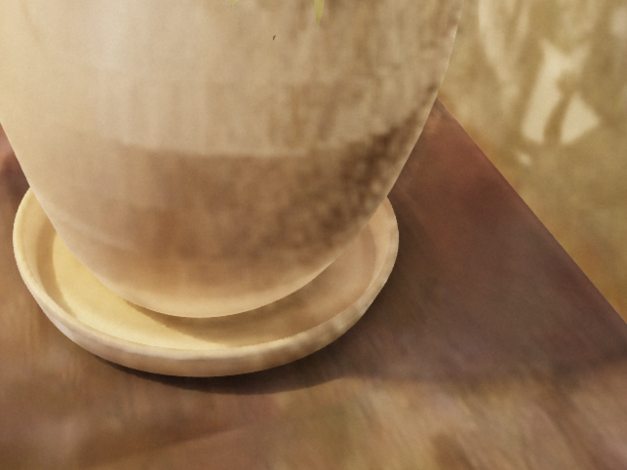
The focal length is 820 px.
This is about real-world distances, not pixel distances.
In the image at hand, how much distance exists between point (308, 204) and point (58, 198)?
0.266 feet

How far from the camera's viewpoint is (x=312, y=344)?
11.72 inches

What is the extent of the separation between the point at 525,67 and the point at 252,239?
0.237 meters

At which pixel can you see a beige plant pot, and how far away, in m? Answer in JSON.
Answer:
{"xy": [73, 62], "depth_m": 0.220}

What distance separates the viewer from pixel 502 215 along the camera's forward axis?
15.84 inches

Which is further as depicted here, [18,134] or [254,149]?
[18,134]

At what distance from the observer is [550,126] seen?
42.0cm

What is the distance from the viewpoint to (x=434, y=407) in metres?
0.298

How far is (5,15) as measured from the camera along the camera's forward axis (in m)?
0.226

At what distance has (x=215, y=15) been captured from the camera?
8.24 inches

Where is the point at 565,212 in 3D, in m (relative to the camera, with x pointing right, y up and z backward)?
(0.124, 0.011, -0.415)

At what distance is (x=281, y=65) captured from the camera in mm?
220

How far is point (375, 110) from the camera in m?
0.246

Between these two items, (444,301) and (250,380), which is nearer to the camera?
(250,380)

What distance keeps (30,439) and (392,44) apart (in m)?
0.171

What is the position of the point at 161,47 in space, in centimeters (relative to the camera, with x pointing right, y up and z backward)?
(-4.0, 4.9, -21.3)

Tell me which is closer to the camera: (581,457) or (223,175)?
(223,175)

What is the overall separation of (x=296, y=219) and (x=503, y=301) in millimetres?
128
